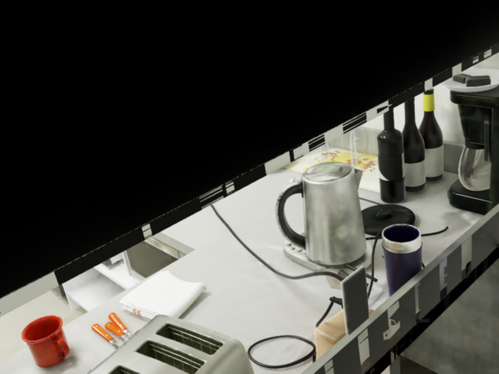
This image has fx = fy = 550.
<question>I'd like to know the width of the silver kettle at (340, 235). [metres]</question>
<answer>The silver kettle at (340, 235) measures 0.21 meters across.</answer>
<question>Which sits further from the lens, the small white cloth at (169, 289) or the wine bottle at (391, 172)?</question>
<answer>Of the wine bottle at (391, 172) and the small white cloth at (169, 289), the one sitting further away is the wine bottle.</answer>
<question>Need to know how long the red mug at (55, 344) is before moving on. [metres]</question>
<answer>The maximum extent of the red mug at (55, 344) is roughly 0.12 meters.</answer>
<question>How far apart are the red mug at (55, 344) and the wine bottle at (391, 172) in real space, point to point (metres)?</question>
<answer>A straight line from the red mug at (55, 344) to the wine bottle at (391, 172) would be 1.01 meters long.</answer>
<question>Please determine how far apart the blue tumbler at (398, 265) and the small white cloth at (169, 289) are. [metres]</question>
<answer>distance from the blue tumbler at (398, 265) to the small white cloth at (169, 289) is roughly 0.57 meters</answer>
